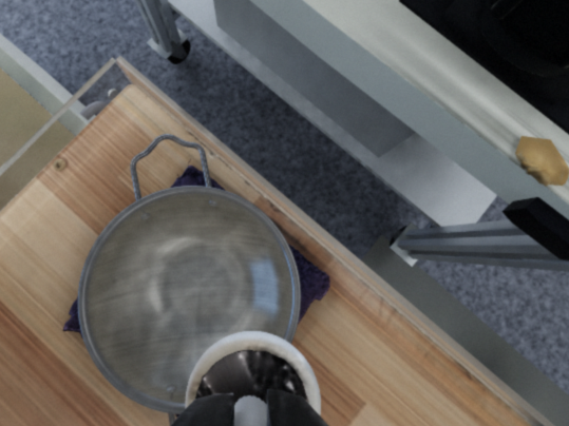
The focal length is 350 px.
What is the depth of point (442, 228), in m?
0.529
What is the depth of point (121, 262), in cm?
17.1
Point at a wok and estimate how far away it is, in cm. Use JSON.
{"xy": [195, 255], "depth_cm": 18.6}
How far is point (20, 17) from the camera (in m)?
0.784
